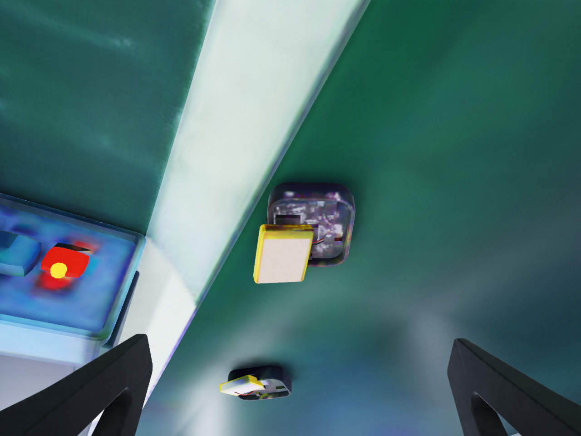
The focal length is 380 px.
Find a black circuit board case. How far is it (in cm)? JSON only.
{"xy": [294, 243], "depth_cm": 18.4}
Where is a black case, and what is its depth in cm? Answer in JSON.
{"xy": [242, 388], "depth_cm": 30.3}
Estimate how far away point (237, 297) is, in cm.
25.0
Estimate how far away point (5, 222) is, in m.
0.178
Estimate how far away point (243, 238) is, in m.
0.209
